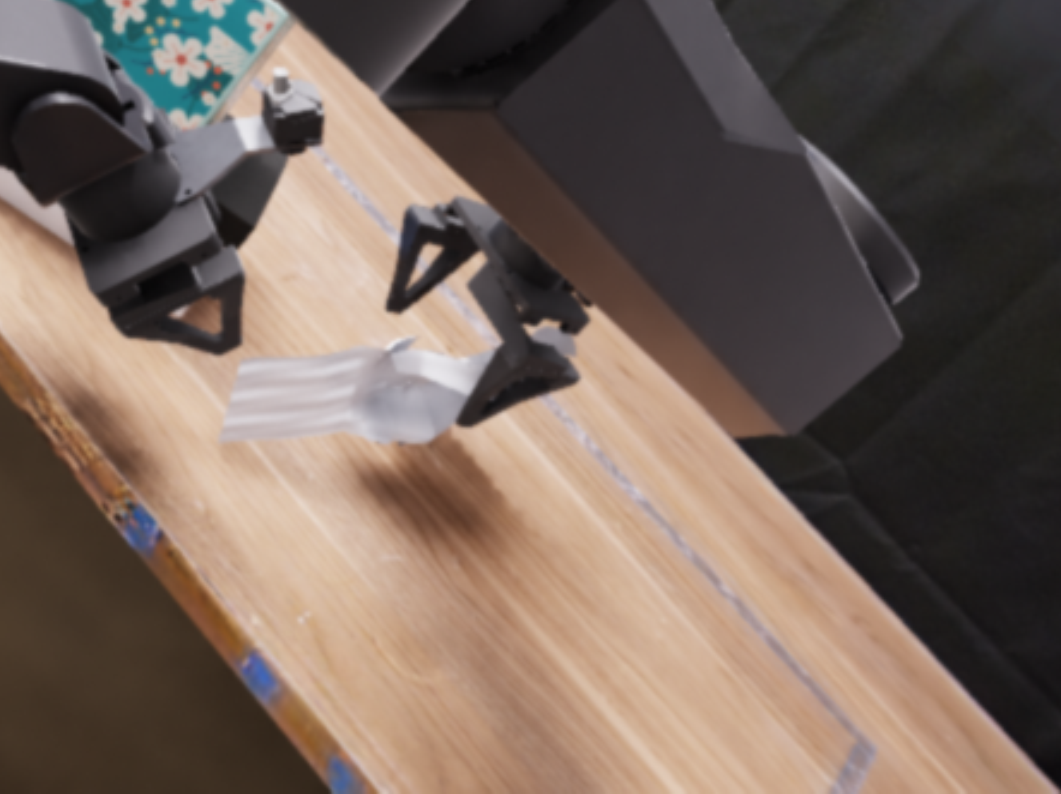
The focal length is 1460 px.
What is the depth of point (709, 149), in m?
0.42
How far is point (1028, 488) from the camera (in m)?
1.33
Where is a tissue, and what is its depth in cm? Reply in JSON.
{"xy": [421, 382], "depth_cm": 95.3}
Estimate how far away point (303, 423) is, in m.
0.88
